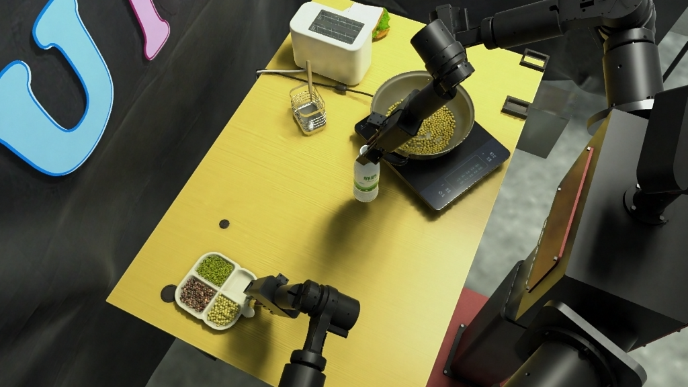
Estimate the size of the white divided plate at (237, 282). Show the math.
True size ≈ 15.2 cm
Edge pixels: (203, 320), (239, 265)
Size in pixels = √((239 - 203)² + (320 - 265)²) = 66 px
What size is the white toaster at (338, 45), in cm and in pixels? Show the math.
True size ≈ 24.4 cm
Edge pixels: (290, 28), (370, 57)
Size in pixels = √((370 - 290)² + (57 - 28)²) = 85 px
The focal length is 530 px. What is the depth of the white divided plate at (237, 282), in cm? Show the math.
Depth = focal length × true size / size in pixels = 530 × 15.2 / 66 = 122.1 cm
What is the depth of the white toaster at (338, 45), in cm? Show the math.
Depth = focal length × true size / size in pixels = 530 × 24.4 / 85 = 152.1 cm
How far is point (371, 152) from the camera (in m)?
1.095
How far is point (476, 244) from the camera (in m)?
1.322
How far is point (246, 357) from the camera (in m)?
1.204
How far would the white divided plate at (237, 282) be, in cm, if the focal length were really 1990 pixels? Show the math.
Depth = focal length × true size / size in pixels = 1990 × 15.2 / 66 = 458.3 cm
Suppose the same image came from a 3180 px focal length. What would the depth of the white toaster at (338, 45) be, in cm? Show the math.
Depth = focal length × true size / size in pixels = 3180 × 24.4 / 85 = 912.8 cm
